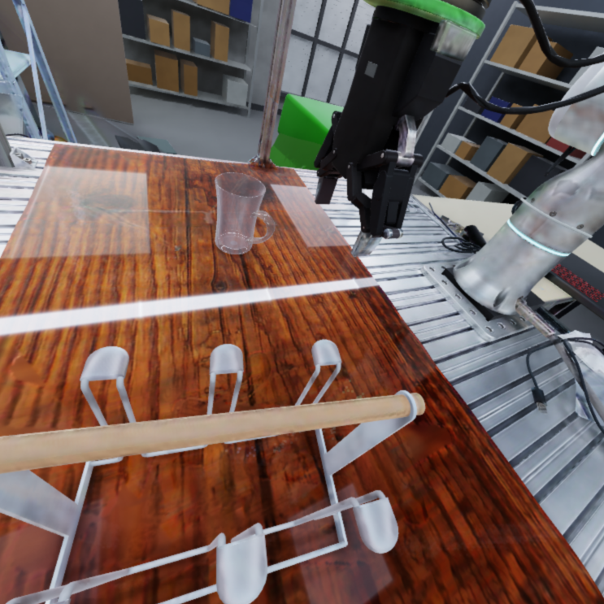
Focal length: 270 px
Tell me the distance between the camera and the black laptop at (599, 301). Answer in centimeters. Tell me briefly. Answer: I'd say 83.1 cm.
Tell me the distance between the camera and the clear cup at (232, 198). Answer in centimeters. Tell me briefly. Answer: I'd say 42.6 cm.
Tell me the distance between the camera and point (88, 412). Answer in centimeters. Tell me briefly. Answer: I'd say 31.0 cm.
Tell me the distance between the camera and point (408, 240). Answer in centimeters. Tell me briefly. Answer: I'd say 75.1 cm.
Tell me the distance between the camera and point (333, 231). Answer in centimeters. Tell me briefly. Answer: I'd say 67.5 cm.
